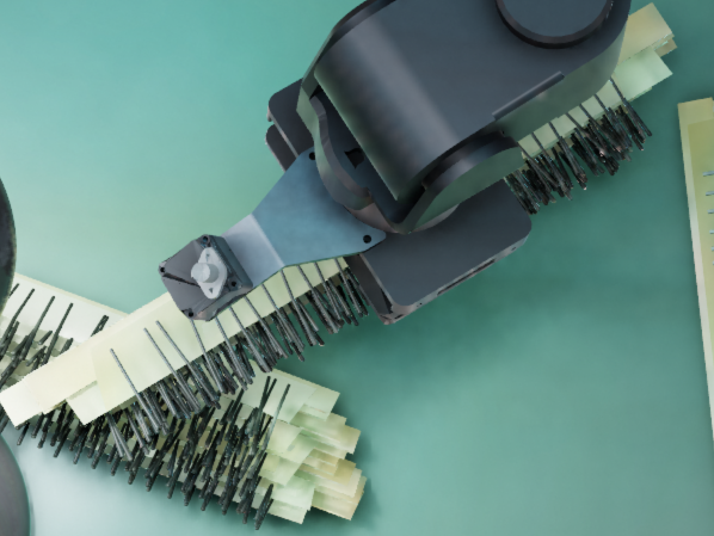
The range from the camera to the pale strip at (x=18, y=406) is 115.5 centimeters.
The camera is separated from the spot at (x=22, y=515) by 119.4 centimeters.
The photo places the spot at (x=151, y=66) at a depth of 125.7 centimeters.
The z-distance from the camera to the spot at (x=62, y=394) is 114.4 centimeters.
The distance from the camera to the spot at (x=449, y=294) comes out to 123.1 centimeters.
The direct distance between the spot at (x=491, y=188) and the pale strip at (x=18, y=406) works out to 22.4 centimeters.
